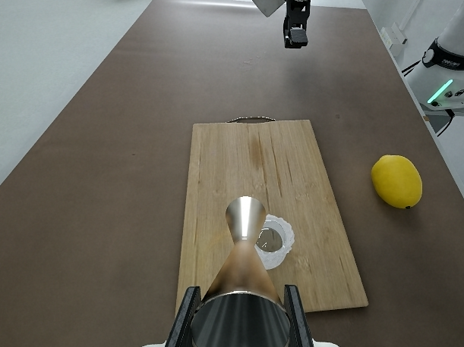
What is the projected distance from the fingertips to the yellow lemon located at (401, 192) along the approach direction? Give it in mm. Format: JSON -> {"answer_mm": 196}
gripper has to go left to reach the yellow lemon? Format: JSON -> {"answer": false}
